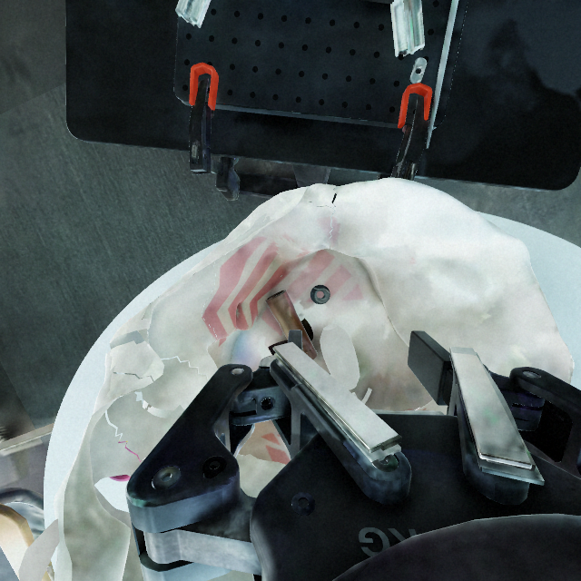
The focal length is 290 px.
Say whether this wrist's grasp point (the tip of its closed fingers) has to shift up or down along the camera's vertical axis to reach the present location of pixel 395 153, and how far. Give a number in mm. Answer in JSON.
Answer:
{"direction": "up", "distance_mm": 188}

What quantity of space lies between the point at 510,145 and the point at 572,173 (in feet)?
0.249

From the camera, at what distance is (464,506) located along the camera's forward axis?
0.200ft

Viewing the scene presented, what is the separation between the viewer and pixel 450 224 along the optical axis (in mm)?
190

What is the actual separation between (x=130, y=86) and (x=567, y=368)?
486 mm

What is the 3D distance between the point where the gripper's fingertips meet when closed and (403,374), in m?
0.244

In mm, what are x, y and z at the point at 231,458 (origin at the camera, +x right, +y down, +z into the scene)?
(-14, 41, 70)

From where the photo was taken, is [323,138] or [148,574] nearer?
[148,574]

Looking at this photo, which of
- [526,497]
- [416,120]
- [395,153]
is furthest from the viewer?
[395,153]

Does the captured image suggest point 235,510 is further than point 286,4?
No

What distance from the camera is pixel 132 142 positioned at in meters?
0.348

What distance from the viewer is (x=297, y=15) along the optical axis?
292 millimetres

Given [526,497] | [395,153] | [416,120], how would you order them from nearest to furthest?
[526,497] < [416,120] < [395,153]

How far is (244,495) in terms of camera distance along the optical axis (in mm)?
70

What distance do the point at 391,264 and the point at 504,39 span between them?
0.288 metres

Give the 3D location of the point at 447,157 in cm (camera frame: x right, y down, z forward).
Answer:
(17.8, -15.2, 32.5)

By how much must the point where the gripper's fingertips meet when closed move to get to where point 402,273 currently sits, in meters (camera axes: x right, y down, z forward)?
(0.057, -0.044, 0.073)

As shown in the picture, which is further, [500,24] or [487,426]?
[500,24]

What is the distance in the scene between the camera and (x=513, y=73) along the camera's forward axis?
1.006ft

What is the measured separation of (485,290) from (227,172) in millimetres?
328

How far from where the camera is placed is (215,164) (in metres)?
0.359

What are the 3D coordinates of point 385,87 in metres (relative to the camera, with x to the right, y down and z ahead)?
(0.098, -0.211, 0.296)

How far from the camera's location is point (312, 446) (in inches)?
3.03

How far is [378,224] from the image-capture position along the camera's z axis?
20.8 cm

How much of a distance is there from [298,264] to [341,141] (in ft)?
0.496

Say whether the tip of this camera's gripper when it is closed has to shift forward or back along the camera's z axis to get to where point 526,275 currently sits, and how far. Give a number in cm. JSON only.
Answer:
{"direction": "forward", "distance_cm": 2.6}

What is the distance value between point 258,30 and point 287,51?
37mm
